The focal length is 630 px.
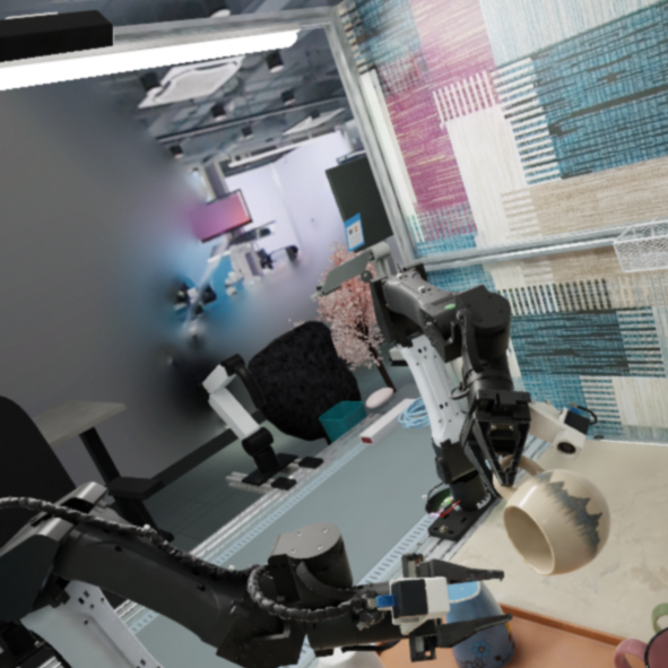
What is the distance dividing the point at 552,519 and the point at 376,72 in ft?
3.258

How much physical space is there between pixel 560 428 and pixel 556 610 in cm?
29.6

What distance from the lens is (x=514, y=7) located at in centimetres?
101.8

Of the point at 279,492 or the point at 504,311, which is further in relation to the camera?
the point at 279,492

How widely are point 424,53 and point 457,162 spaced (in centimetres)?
20.5

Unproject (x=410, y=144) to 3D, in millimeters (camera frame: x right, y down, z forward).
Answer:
(163, -388, 1295)

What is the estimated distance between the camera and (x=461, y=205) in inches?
49.94

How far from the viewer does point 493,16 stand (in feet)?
3.448

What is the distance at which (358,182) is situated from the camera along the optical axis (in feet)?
5.055

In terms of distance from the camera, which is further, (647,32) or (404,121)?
(404,121)

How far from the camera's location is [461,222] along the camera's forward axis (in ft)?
4.223

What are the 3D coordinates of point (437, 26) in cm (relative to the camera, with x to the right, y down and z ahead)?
(19.2, -55.2, 113.6)

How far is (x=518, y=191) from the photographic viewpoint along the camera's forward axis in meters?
1.160

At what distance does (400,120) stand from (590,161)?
16.33 inches

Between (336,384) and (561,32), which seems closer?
(561,32)

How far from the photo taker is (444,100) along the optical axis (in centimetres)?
119.1

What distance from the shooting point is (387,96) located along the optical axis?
128.8 centimetres

